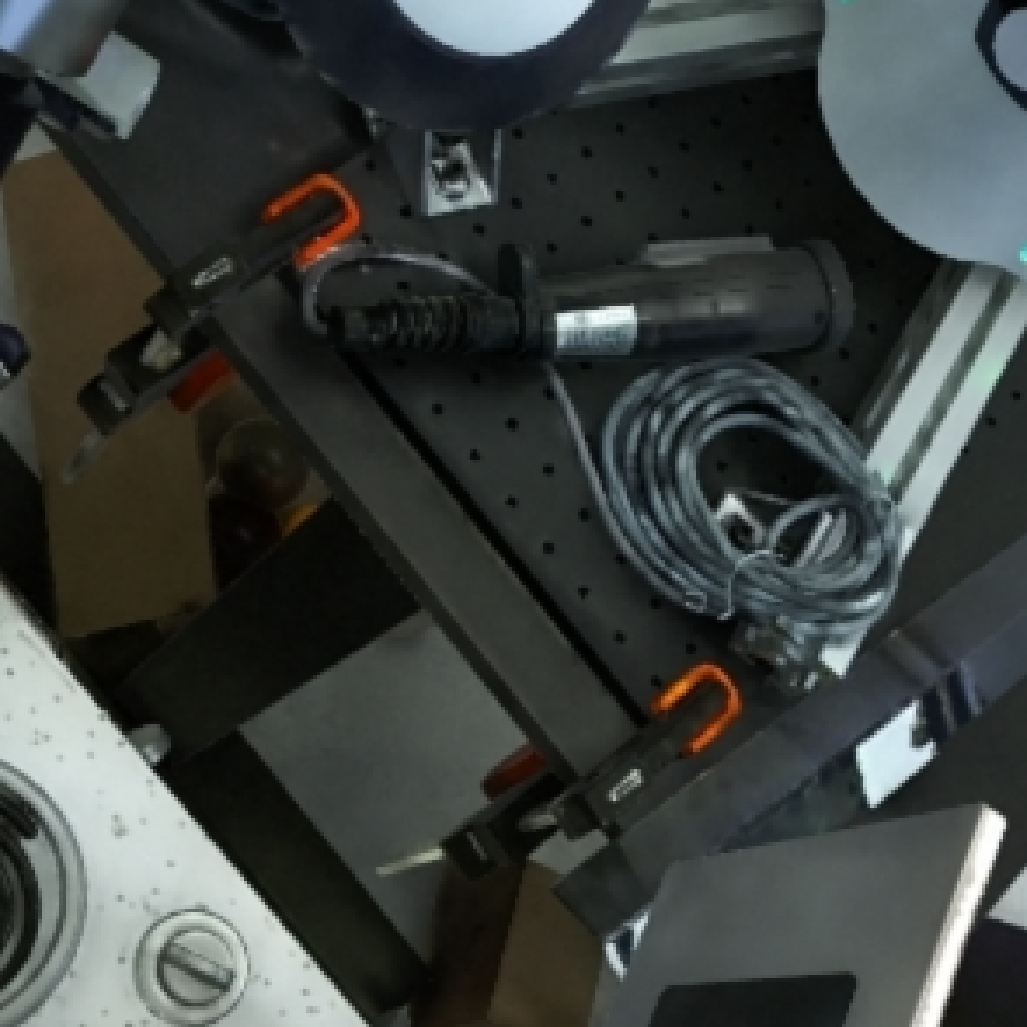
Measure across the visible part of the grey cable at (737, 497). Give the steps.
Physical span ≈ 13.1 cm
Opposite edges: (596, 503), (887, 492)
Span in the image = √((887 - 596)² + (503 - 492)²) = 291 px
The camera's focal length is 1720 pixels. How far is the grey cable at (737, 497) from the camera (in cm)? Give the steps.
Distance = focal length · physical span / span in the image = 1720 · 13.1 / 291 = 77.4 cm
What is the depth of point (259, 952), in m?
0.811
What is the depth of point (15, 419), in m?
1.403
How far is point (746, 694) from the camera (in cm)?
77.0
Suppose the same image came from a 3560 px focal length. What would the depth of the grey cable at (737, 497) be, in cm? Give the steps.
Distance = focal length · physical span / span in the image = 3560 · 13.1 / 291 = 160.3 cm
